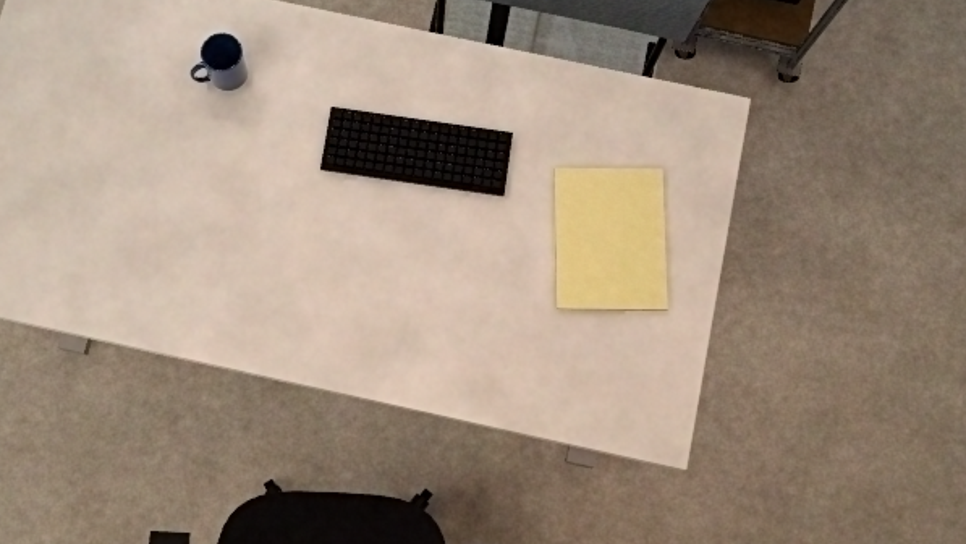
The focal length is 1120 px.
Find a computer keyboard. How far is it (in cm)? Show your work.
Position in the image: (351, 143)
Edges: (325, 138), (507, 164)
Size in pixels = sqrt((507 - 325)^2 + (164 - 138)^2) = 184 px
Actual size: about 35.8 cm
Distance from the camera = focal length * actual size / size in pixels = 1120 * 35.8 / 184 = 217.9 cm
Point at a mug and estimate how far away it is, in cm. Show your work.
Position in the image: (219, 60)
Edges: (213, 85), (236, 37)
Size in pixels = sqrt((236 - 213)^2 + (85 - 37)^2) = 53 px
Actual size: about 10.6 cm
Distance from the camera = focal length * actual size / size in pixels = 1120 * 10.6 / 53 = 224.0 cm
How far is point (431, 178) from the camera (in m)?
2.171
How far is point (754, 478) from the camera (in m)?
2.785
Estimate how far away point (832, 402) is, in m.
2.823
